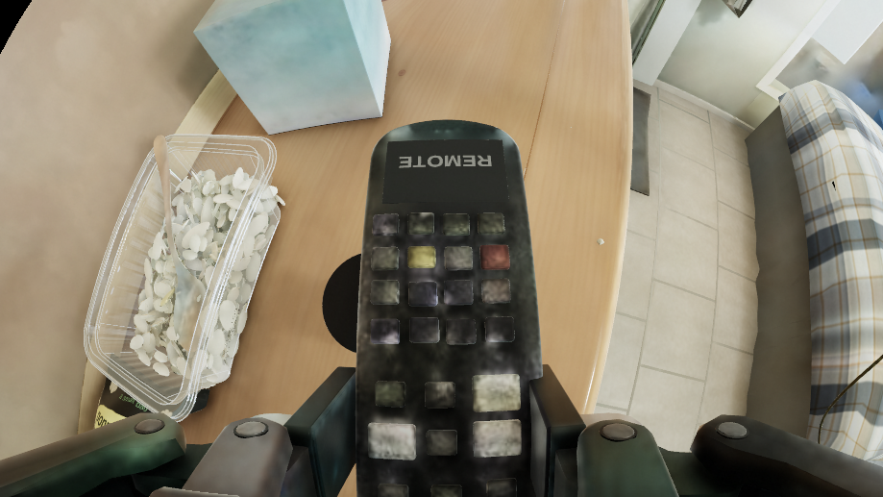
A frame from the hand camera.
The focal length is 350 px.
In the left-right direction, the blue tissue box at (x=271, y=37) is displaced from the claw by 119 mm left.
To line the gripper up with the blue tissue box at (x=271, y=37) in its own frame, it must move 188 mm up.
Moving straight along its axis, the tool tip reaches the level of the blue tissue box at (x=271, y=37) after 94 mm.
